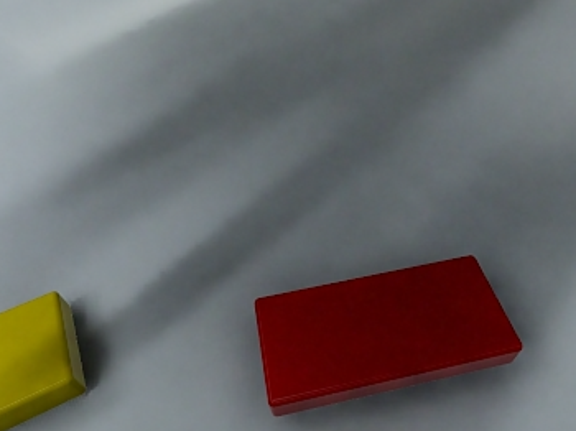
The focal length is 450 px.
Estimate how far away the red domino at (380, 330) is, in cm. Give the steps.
Real span ~ 4.2 cm
Edges: (261, 358), (500, 303)
Apparent span = sqrt((500 - 261)**2 + (358 - 303)**2) = 245 px
Depth = focal length * real span / apparent span = 450 * 4.2 / 245 = 7.7 cm
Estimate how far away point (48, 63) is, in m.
0.15
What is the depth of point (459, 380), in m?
0.08
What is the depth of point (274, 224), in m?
0.10
